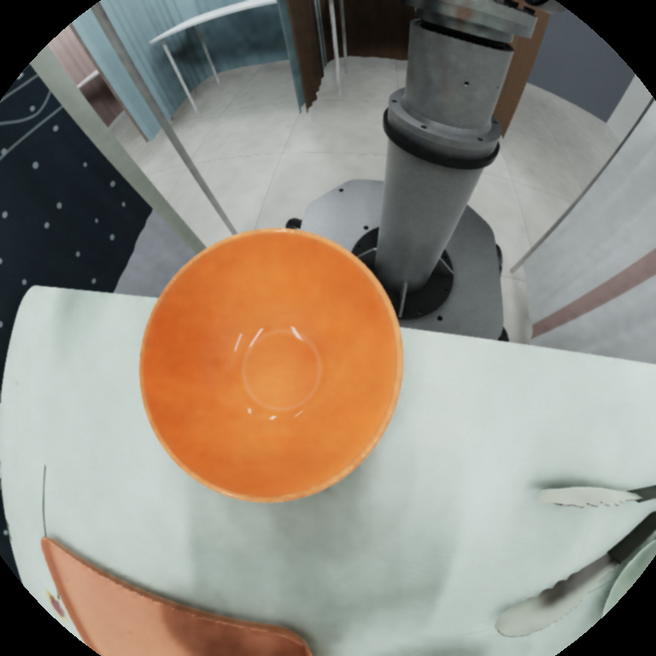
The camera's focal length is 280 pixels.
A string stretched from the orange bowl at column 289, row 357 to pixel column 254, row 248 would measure 6.1 cm.
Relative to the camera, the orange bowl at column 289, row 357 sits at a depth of 14.9 cm.
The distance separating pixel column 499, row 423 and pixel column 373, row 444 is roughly 9.3 cm.
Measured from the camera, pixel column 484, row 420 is 13.1 cm away.
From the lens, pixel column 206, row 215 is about 112.5 cm away.
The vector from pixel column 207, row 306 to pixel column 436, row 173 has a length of 27.4 cm.
